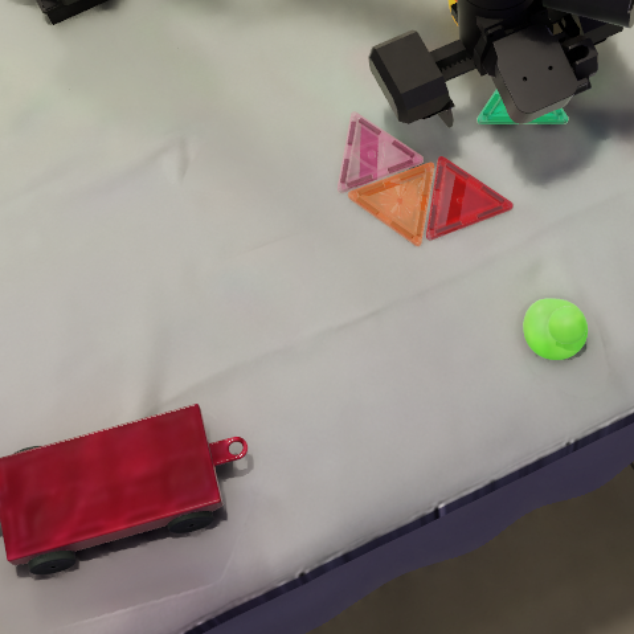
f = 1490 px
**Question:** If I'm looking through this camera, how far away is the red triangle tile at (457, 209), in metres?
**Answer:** Approx. 1.148 meters

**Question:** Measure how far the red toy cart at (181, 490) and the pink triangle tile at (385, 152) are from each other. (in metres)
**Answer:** Approx. 0.318 meters

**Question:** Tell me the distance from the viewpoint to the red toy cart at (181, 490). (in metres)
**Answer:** Approx. 1.046 meters

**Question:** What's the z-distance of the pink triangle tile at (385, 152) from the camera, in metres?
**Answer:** Approx. 1.174 meters

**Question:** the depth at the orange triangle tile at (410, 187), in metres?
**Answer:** Approx. 1.160 meters

